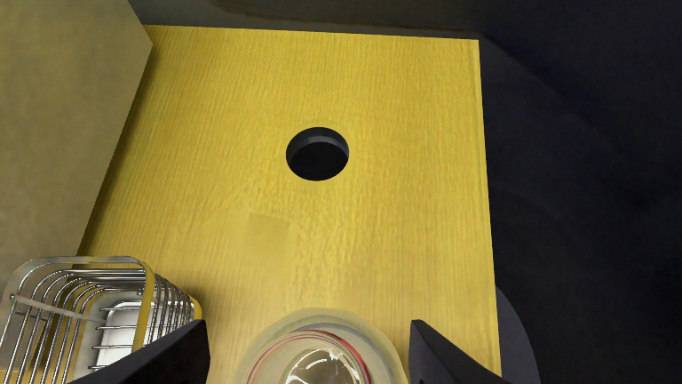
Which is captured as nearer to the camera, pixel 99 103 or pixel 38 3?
pixel 38 3

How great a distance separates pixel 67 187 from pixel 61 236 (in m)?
0.036

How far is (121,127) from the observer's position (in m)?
0.369

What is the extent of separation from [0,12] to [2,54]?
0.024m

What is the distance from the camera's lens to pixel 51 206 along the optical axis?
0.965 feet

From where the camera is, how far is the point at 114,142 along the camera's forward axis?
360 millimetres

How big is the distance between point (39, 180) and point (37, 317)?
9.1 cm

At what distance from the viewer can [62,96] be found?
297 mm

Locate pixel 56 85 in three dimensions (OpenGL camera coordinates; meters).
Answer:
(-0.196, 0.073, -0.291)

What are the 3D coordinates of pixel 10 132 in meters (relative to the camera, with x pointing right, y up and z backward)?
(-0.200, 0.036, -0.256)

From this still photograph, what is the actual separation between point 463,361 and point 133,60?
1.305 ft

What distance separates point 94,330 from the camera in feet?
0.990

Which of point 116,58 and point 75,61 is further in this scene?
point 116,58

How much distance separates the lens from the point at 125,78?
371mm

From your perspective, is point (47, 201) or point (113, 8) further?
point (113, 8)

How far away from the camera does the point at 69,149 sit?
30.8 centimetres

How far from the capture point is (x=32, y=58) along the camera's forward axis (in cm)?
26.9
